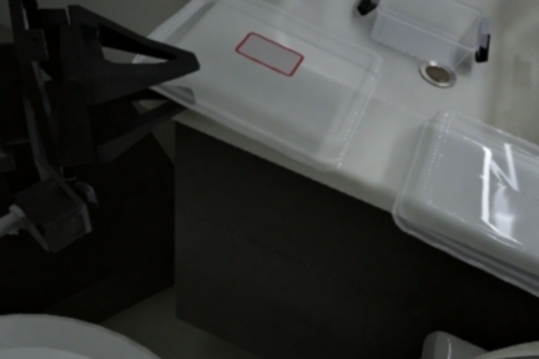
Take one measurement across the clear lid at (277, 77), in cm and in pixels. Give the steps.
Actual span ≈ 15.5 cm
Opposite edges: (161, 23), (363, 118)
Apparent span = √((363 - 161)² + (118 - 23)²) = 223 px
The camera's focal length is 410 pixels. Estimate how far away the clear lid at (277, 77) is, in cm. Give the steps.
Depth = focal length · actual span / apparent span = 410 · 15.5 / 223 = 28.5 cm
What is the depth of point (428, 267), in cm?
37.7
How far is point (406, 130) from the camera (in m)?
0.343
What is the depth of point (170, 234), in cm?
90.6
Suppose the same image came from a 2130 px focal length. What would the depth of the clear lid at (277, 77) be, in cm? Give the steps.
Depth = focal length · actual span / apparent span = 2130 · 15.5 / 223 = 148.0 cm
